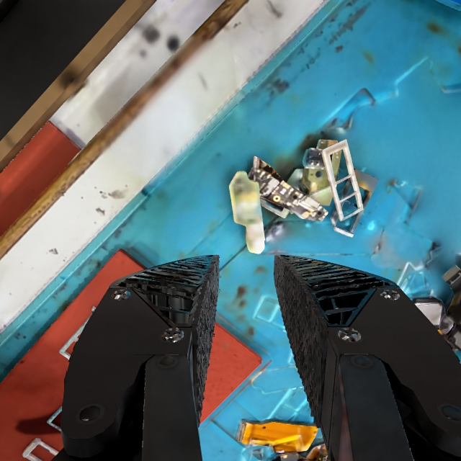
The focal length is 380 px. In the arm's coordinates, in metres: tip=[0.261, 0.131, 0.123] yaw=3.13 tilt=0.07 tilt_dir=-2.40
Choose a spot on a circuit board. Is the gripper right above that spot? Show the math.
Circuit board: pixel (306, 210)
Going straight down, the gripper lands at: (237, 233)
Error right in the picture ≈ 0.034 m
Error up in the picture ≈ 0.014 m
Picture right, in the arm's axes = (cos(yaw), sin(yaw)) = (cos(3.13), sin(3.13)) = (-1.000, 0.012)
Picture up, in the arm's axes = (-sin(yaw), cos(yaw)) = (-0.012, -1.000)
Move = error right * picture right + error up * picture up = 0.034 * (-1.000, 0.012) + 0.014 * (-0.012, -1.000) = (-0.034, -0.014) m
Target = tip + move = (0.261, 0.131) + (-0.034, -0.014) = (0.227, 0.117) m
Length of the move = sqrt((-0.034)^2 + (-0.014)^2) = 0.037 m
Lined up (within 0.02 m)? 0.037 >= 0.02, so no
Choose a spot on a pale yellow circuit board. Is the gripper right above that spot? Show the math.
Pale yellow circuit board: pixel (245, 190)
Going straight down, the gripper lands at: (237, 233)
Error right in the picture ≈ 0.003 m
Error up in the picture ≈ 0.024 m
Picture right, in the arm's axes = (cos(yaw), sin(yaw)) = (cos(3.13), sin(3.13)) = (-1.000, 0.012)
Picture up, in the arm's axes = (-sin(yaw), cos(yaw)) = (-0.012, -1.000)
Move = error right * picture right + error up * picture up = 0.003 * (-1.000, 0.012) + 0.024 * (-0.012, -1.000) = (-0.003, -0.024) m
Target = tip + move = (0.261, 0.131) + (-0.003, -0.024) = (0.258, 0.107) m
Length of the move = sqrt((-0.003)^2 + (-0.024)^2) = 0.024 m
Lined up (within 0.02 m)? 0.024 >= 0.02, so no
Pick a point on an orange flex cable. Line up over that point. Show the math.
Orange flex cable: pixel (252, 433)
Going straight down, the gripper lands at: (237, 233)
Error right in the picture ≈ 0.009 m
Error up in the picture ≈ -0.124 m
Picture right, in the arm's axes = (cos(yaw), sin(yaw)) = (cos(3.13), sin(3.13)) = (-1.000, 0.012)
Picture up, in the arm's axes = (-sin(yaw), cos(yaw)) = (-0.012, -1.000)
Move = error right * picture right + error up * picture up = 0.009 * (-1.000, 0.012) + (-0.124) * (-0.012, -1.000) = (-0.008, 0.124) m
Target = tip + move = (0.261, 0.131) + (-0.008, 0.124) = (0.253, 0.255) m
Length of the move = sqrt((-0.008)^2 + 0.124^2) = 0.124 m
Lined up before moving (within 0.02 m)? 0.124 >= 0.02, so no
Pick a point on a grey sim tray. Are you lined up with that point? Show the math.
Grey sim tray: pixel (363, 183)
Going straight down, the gripper lands at: (237, 233)
Error right in the picture ≈ 0.065 m
Error up in the picture ≈ 0.027 m
Picture right, in the arm's axes = (cos(yaw), sin(yaw)) = (cos(3.13), sin(3.13)) = (-1.000, 0.012)
Picture up, in the arm's axes = (-sin(yaw), cos(yaw)) = (-0.012, -1.000)
Move = error right * picture right + error up * picture up = 0.065 * (-1.000, 0.012) + 0.027 * (-0.012, -1.000) = (-0.065, -0.026) m
Target = tip + move = (0.261, 0.131) + (-0.065, -0.026) = (0.196, 0.105) m
Length of the move = sqrt((-0.065)^2 + (-0.026)^2) = 0.070 m
Lined up (within 0.02 m)? 0.070 >= 0.02, so no
